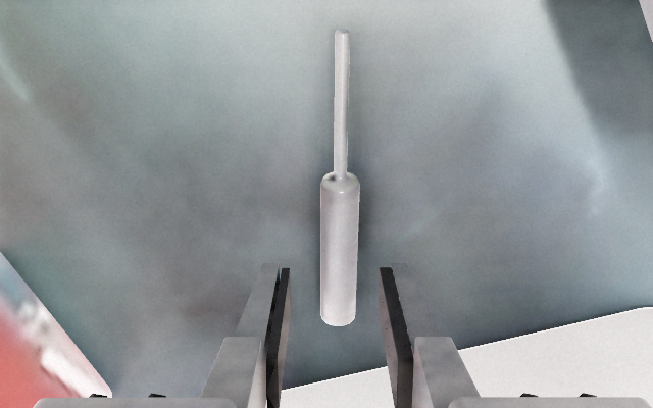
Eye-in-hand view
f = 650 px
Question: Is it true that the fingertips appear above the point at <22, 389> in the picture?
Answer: Yes.

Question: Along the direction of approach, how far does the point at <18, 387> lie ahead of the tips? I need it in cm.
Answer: That'd be 0.6 cm.

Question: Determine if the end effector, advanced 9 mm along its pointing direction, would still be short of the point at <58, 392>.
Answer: Yes.

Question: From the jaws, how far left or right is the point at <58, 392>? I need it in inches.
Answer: From here, 3.3 in left.

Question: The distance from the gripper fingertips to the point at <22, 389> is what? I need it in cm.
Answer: Distance is 9.4 cm.

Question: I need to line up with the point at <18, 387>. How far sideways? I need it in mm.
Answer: Roughly 87 mm left.

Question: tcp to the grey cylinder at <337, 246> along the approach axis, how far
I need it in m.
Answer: 0.017 m along the approach axis.

